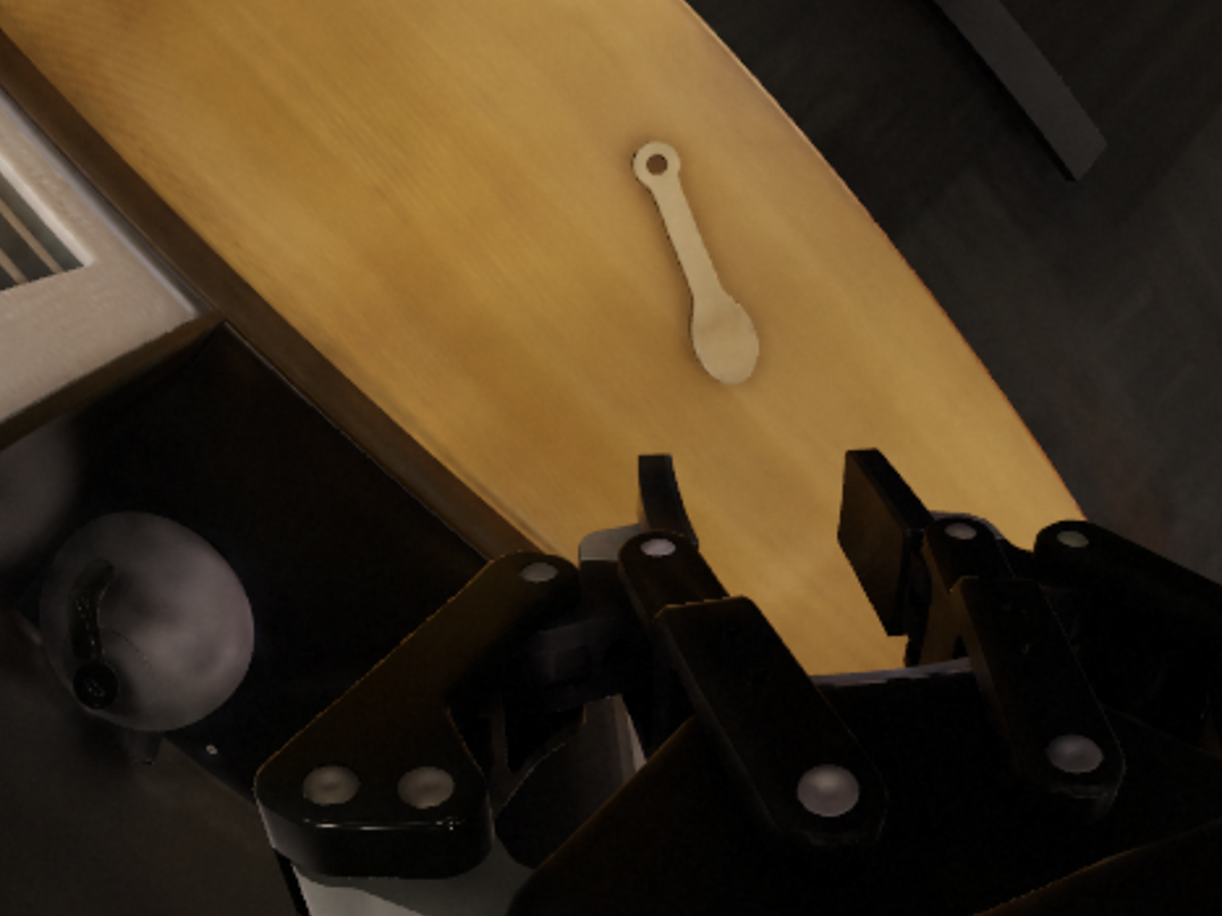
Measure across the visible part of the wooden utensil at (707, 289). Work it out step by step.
Real size ≈ 15.6 cm
Edges: (657, 141), (738, 381)
Size in the image = sqrt((738 - 657)^2 + (381 - 141)^2) = 253 px
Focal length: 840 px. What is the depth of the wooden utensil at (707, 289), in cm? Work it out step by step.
Depth = focal length * real size / size in the image = 840 * 15.6 / 253 = 51.8 cm
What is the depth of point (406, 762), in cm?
7.7
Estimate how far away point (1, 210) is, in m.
0.328
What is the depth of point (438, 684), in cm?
9.0
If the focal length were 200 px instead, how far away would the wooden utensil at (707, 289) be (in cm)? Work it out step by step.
Depth = focal length * real size / size in the image = 200 * 15.6 / 253 = 12.3 cm
